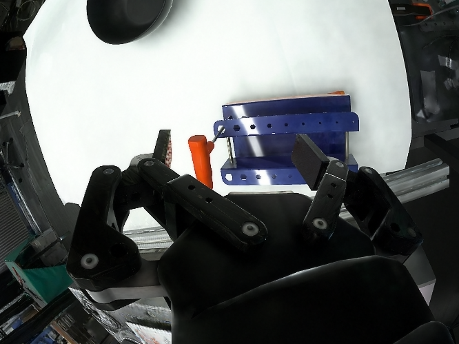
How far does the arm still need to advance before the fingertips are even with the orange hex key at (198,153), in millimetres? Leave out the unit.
67

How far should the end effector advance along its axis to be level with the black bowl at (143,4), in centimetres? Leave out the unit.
30.9

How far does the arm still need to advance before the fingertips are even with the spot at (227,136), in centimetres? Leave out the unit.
12.8

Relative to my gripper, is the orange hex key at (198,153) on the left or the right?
left

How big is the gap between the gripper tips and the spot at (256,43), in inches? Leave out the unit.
9.1

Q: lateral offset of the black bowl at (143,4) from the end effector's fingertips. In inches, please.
left by 4.4

